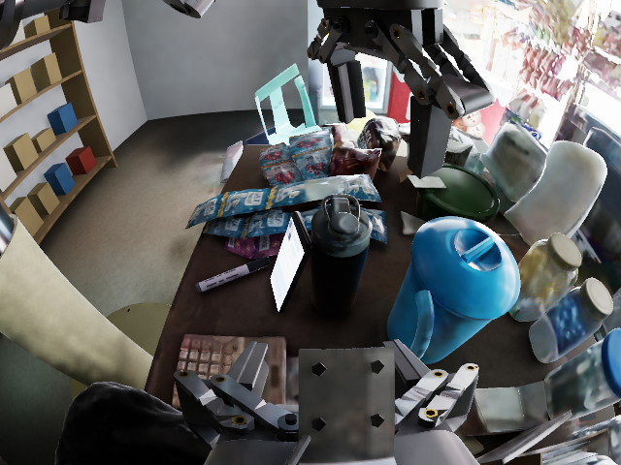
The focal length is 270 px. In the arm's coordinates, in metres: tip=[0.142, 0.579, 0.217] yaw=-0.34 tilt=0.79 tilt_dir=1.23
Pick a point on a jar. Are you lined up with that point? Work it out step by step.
Jar: pixel (569, 333)
Going straight down, the gripper lands at: (318, 394)
Gap right in the image ~ 0.380 m
Gap up in the image ~ 0.002 m
Image right, in the arm's axes = (cos(yaw), sin(yaw)) = (cos(-0.34), sin(-0.34)) = (0.943, -0.333)
Image up, in the arm's axes = (-sin(yaw), cos(yaw)) = (0.333, 0.943)
Move = gap right * image right + gap up * image up = 0.380 * (0.943, -0.333) + 0.002 * (0.333, 0.943) = (0.359, -0.125) m
Target = tip + move = (0.142, 0.579) + (0.359, -0.125) = (0.501, 0.454) m
Length of the move = sqrt(0.359**2 + (-0.125)**2) = 0.380 m
Lined up (within 0.02 m)? 0.380 >= 0.02, so no
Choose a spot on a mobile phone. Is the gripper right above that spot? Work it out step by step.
Mobile phone: pixel (295, 240)
Going straight down, the gripper lands at: (318, 394)
Gap right in the image ~ -0.031 m
Gap up in the image ~ 0.171 m
Image right, in the arm's axes = (cos(yaw), sin(yaw)) = (cos(-0.34), sin(-0.34)) = (0.943, -0.333)
Image up, in the arm's axes = (-sin(yaw), cos(yaw)) = (0.333, 0.943)
Move = gap right * image right + gap up * image up = -0.031 * (0.943, -0.333) + 0.171 * (0.333, 0.943) = (0.028, 0.172) m
Target = tip + move = (0.142, 0.579) + (0.028, 0.172) = (0.170, 0.751) m
Length of the move = sqrt(0.028**2 + 0.172**2) = 0.174 m
Lined up (within 0.02 m)? 0.174 >= 0.02, so no
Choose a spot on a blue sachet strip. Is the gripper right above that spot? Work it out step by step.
Blue sachet strip: pixel (302, 190)
Going straight down, the gripper lands at: (318, 394)
Gap right in the image ~ -0.027 m
Gap up in the image ~ 0.348 m
Image right, in the arm's axes = (cos(yaw), sin(yaw)) = (cos(-0.34), sin(-0.34)) = (0.943, -0.333)
Image up, in the arm's axes = (-sin(yaw), cos(yaw)) = (0.333, 0.943)
Move = gap right * image right + gap up * image up = -0.027 * (0.943, -0.333) + 0.348 * (0.333, 0.943) = (0.090, 0.337) m
Target = tip + move = (0.142, 0.579) + (0.090, 0.337) = (0.232, 0.916) m
Length of the move = sqrt(0.090**2 + 0.337**2) = 0.349 m
Lined up (within 0.02 m)? 0.349 >= 0.02, so no
